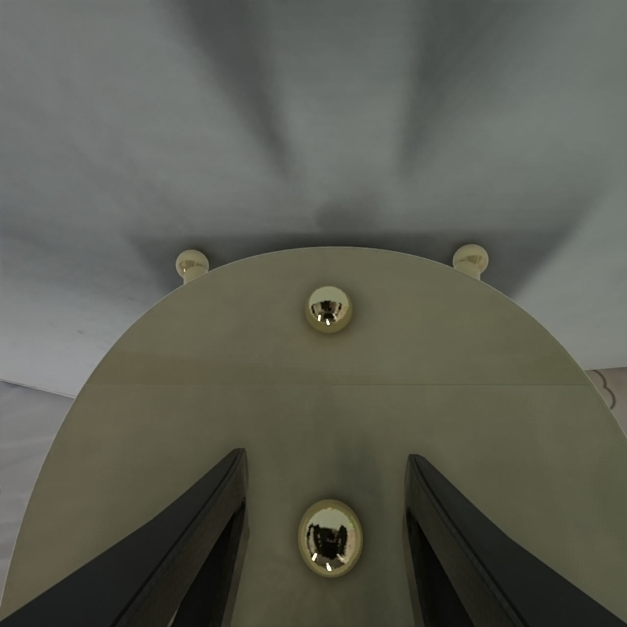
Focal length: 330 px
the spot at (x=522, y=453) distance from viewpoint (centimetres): 12.1
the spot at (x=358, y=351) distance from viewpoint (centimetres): 14.3
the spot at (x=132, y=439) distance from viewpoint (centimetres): 13.0
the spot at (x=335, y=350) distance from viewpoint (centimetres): 14.4
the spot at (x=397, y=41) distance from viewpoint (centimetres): 10.1
